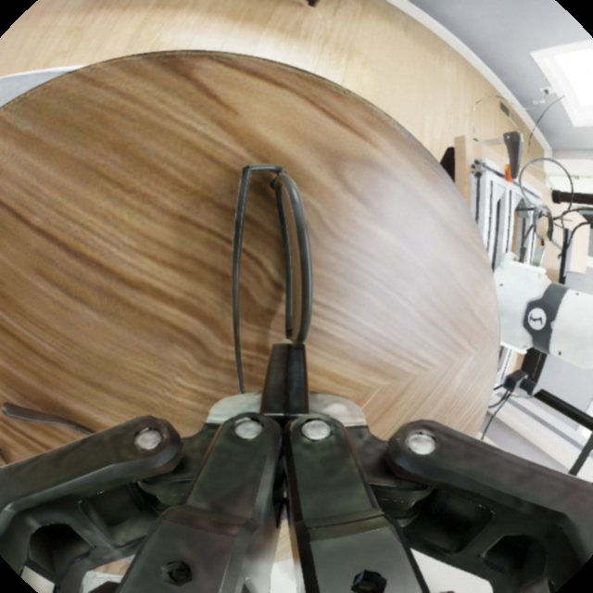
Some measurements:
The sunglasses @ 294,254 are how far from the camera?
3.9 inches

Are the camera and the surface at 93,275 more than 7 inches apart? Yes or no?
No

Camera-to-surface at 151,383 range?
4.0 inches

Say the depth of the surface at 392,334.
5.5 inches

Looking at this photo, what's the depth of the surface at 464,171?
15.3 inches

